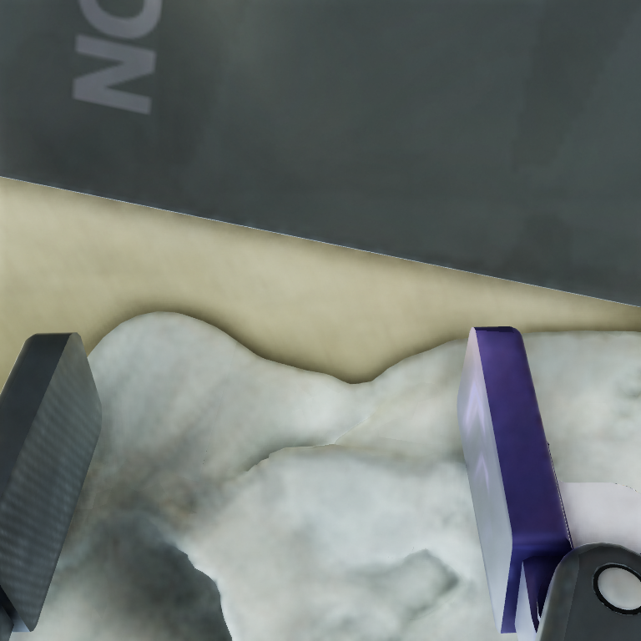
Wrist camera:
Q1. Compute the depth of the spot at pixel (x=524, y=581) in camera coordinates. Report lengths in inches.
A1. 3.0 in

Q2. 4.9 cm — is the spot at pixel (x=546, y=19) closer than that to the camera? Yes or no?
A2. no

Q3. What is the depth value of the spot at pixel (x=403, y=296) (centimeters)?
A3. 14.9 cm

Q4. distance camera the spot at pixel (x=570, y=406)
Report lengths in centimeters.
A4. 13.6 cm

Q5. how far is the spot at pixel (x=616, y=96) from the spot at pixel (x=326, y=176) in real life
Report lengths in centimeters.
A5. 5.4 cm

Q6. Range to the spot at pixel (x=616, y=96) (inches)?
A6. 4.7 in

